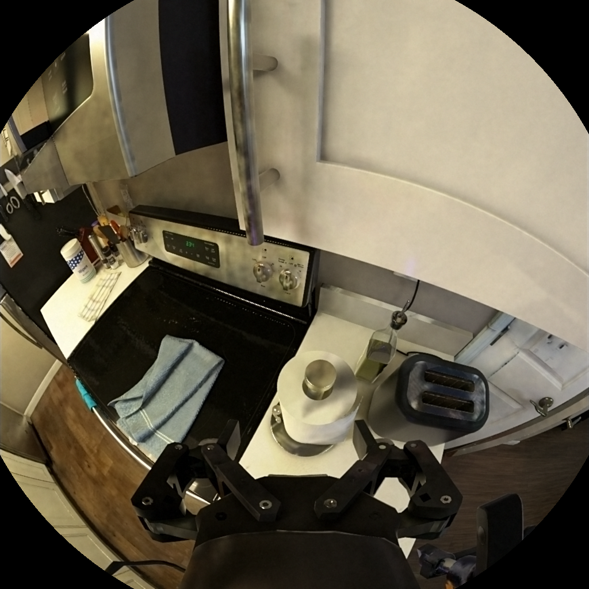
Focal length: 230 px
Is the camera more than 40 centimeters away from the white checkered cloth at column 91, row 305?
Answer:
yes
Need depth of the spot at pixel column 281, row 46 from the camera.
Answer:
about 7.4 centimeters
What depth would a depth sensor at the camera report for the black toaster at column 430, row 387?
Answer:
about 36.4 centimeters
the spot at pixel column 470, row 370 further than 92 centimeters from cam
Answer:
no
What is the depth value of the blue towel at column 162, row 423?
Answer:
about 46.9 centimeters
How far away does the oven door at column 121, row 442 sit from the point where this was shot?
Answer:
about 46.8 centimeters
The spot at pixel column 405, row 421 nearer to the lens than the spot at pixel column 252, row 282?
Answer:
yes
